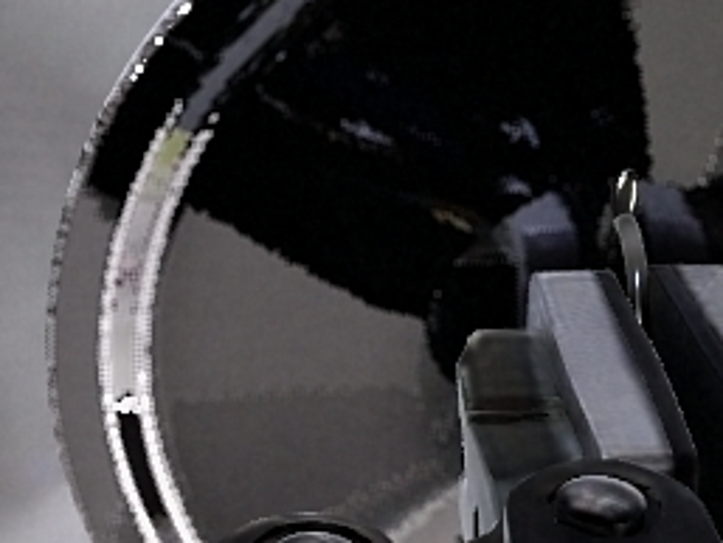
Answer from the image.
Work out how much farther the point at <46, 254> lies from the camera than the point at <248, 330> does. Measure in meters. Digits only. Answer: 0.088
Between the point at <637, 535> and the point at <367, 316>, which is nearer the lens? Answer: point at <637, 535>
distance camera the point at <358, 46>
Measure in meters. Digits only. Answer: 0.161
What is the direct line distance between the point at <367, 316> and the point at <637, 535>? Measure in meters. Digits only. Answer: 0.053
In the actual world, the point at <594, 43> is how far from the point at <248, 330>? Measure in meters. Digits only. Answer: 0.039
